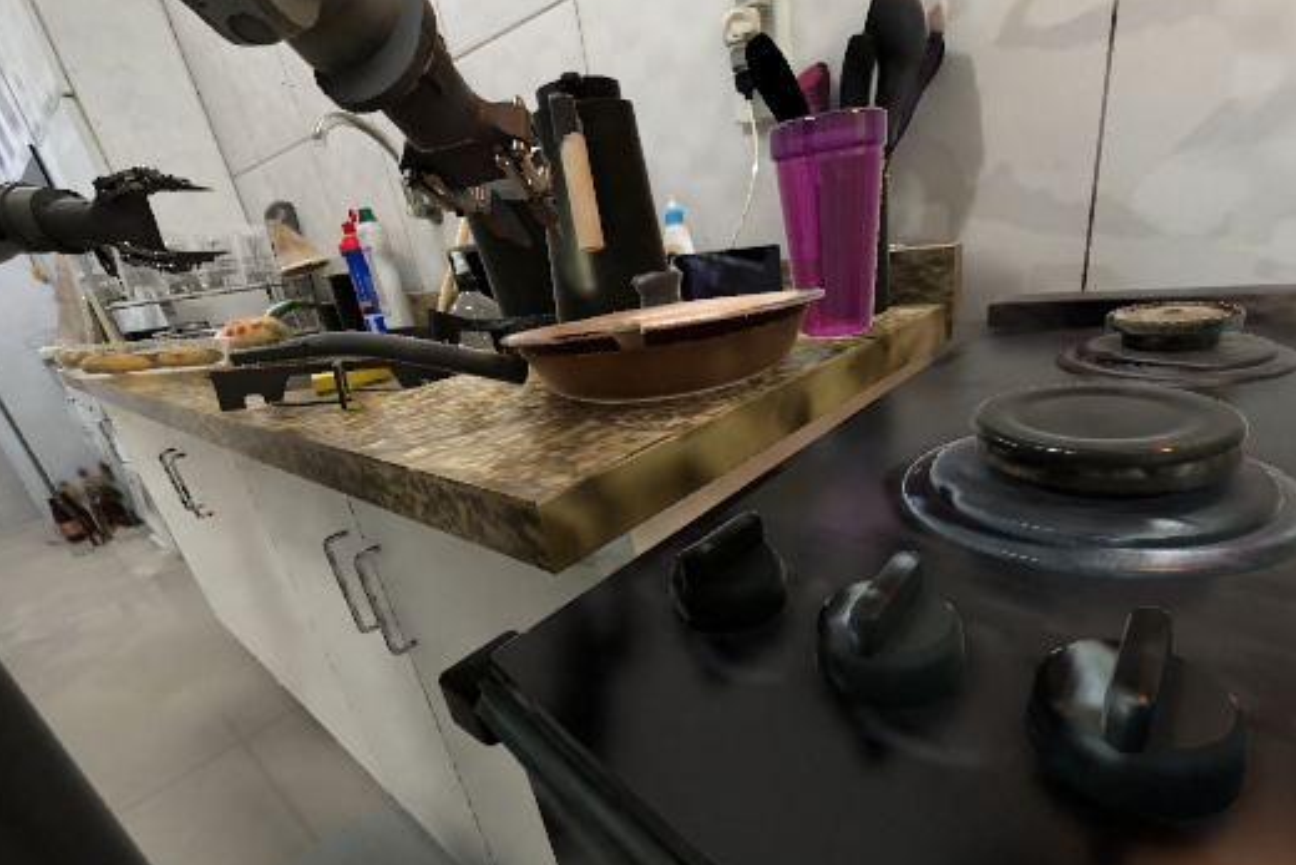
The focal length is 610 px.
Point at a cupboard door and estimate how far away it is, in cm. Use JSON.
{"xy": [277, 594], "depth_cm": 109.9}
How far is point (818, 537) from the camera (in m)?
0.273
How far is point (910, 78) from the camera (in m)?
0.510
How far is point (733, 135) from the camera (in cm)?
77.9
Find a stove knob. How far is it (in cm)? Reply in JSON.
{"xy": [876, 619], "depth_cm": 17.0}
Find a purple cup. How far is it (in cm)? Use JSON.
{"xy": [831, 190], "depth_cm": 51.8}
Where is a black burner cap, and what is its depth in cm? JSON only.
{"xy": [1062, 427], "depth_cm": 25.8}
